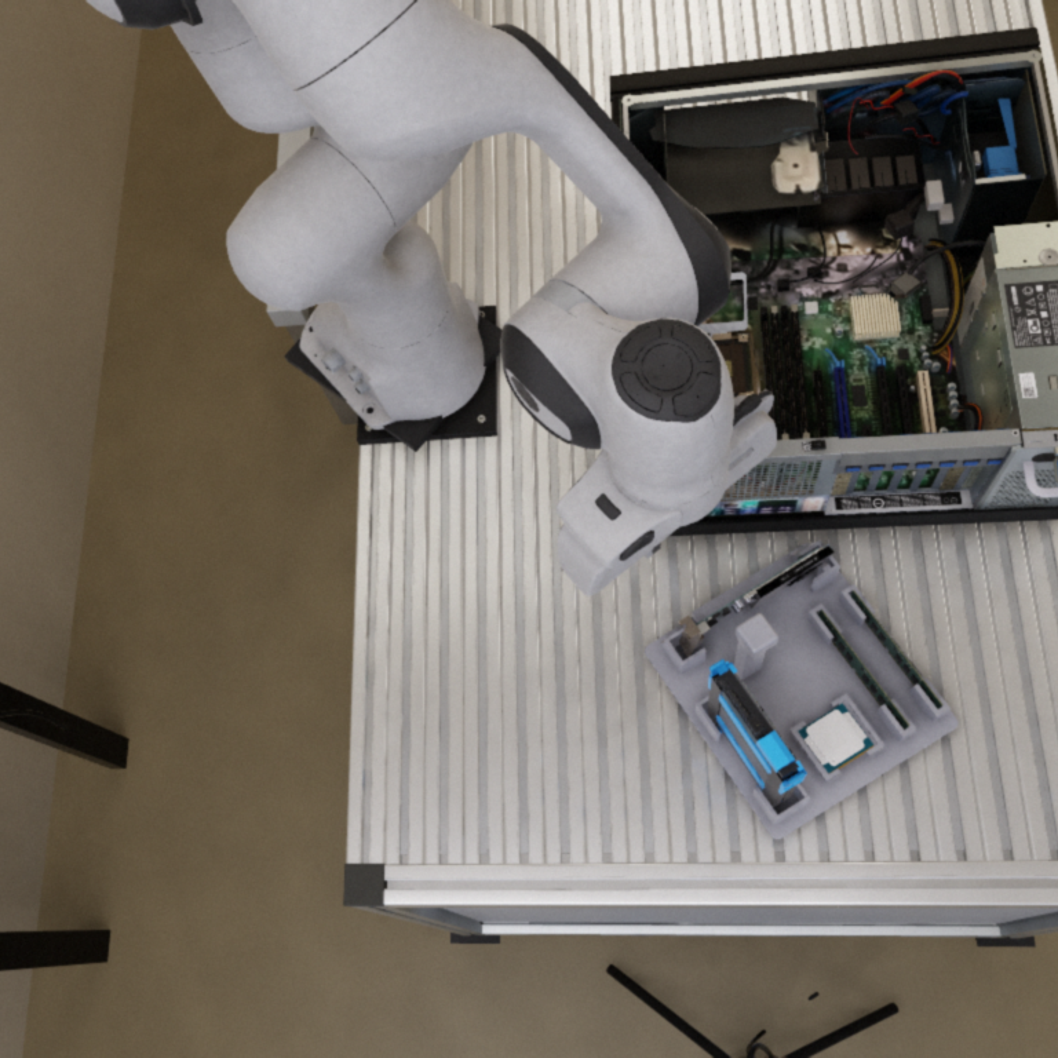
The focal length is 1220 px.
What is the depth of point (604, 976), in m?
1.90
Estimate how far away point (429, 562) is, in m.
1.32
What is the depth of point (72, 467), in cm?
233.4
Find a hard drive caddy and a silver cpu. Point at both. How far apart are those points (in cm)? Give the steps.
Hard drive caddy: at (741, 714), depth ≈ 103.7 cm
Silver cpu: at (831, 748), depth ≈ 115.2 cm
Gap across the image ≈ 12.6 cm
Depth gap = 115.2 - 103.7 = 11.5 cm
Straight-line distance = sqrt(gap across the image^2 + depth gap^2) = sqrt(12.6^2 + 11.5^2) = 17.1 cm
